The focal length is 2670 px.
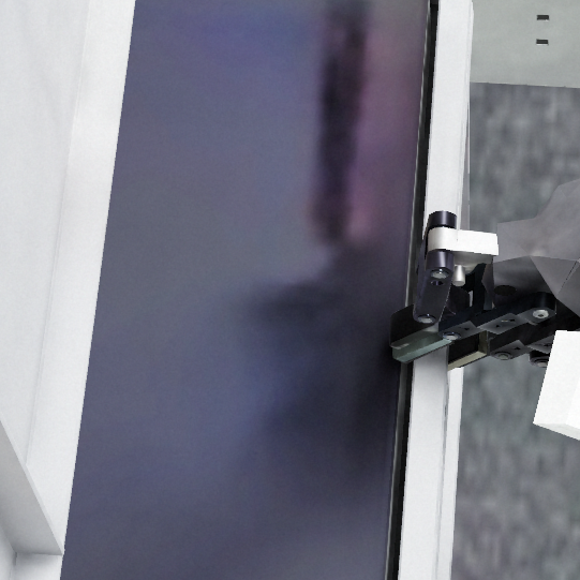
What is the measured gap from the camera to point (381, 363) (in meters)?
1.173

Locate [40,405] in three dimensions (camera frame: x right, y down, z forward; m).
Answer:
(-0.087, 0.040, 0.925)

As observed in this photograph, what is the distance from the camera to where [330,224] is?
3.946 feet

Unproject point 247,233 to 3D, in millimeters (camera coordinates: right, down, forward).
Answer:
(-19, -26, 1204)

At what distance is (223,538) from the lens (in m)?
1.145

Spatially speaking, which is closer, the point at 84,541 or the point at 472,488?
the point at 84,541

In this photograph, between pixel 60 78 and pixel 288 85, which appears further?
pixel 288 85

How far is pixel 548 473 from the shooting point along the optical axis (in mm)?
2060

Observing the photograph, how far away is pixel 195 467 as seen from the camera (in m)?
1.159

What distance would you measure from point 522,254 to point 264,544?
180mm

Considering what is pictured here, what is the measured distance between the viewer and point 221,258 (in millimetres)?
1199

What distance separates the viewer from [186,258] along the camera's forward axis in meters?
1.201

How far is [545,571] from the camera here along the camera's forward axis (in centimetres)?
202.7

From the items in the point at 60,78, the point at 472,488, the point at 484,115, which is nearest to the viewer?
the point at 60,78

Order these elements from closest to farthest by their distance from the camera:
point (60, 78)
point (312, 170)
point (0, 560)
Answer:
point (0, 560)
point (60, 78)
point (312, 170)

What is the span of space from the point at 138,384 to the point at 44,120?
0.282m

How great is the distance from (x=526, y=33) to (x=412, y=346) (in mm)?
950

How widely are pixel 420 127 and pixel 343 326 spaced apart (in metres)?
0.114

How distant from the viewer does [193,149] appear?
1223mm

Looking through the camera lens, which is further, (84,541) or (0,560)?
(84,541)

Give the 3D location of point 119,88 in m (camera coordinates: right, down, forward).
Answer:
(-0.062, -0.074, 0.975)

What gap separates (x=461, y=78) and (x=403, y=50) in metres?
0.038

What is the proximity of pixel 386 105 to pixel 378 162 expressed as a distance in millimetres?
29
